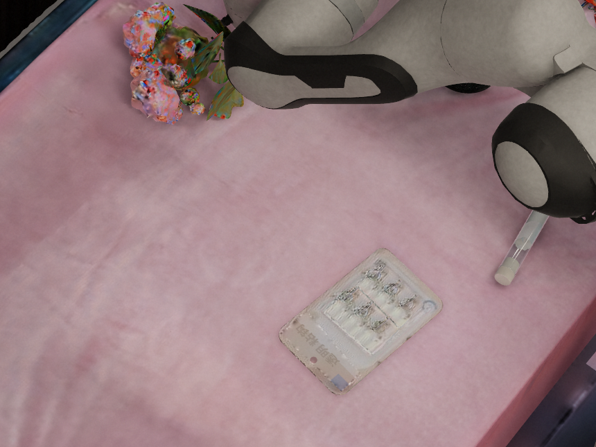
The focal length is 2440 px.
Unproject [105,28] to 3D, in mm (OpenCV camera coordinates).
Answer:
(-228, -230, 2885)

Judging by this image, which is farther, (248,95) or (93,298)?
(93,298)

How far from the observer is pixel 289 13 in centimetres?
241.2

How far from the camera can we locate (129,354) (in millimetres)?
2674

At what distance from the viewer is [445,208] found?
9.230ft

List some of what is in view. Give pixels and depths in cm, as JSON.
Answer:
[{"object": "artificial flower bouquet", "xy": [152, 29], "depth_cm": 277.9}, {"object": "slender cylinder", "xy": [529, 233], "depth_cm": 278.3}]

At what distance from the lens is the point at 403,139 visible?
2858 mm

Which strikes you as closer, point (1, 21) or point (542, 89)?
point (542, 89)

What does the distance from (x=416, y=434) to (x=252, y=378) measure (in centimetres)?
18.9

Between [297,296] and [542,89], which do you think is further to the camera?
[297,296]

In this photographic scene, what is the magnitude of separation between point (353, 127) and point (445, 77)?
59.0 cm

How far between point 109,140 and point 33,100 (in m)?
0.099

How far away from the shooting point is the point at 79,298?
2.705 metres

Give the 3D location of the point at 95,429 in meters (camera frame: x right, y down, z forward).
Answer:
(-0.218, 0.221, 2.623)

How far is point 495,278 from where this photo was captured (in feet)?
9.071

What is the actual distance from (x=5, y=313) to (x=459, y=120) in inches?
23.26

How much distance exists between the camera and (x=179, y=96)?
285.7cm

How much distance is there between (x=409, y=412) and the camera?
267.2cm
